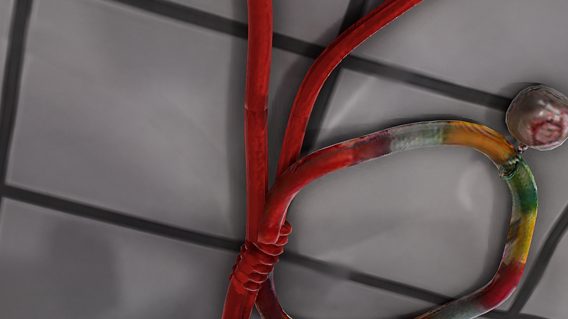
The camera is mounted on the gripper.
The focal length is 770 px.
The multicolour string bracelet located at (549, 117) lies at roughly 11.5 cm from the camera.
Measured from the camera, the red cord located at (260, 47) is 10.9 cm away.
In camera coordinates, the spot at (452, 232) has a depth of 13.1 cm.
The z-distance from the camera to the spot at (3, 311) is 13.8 cm.
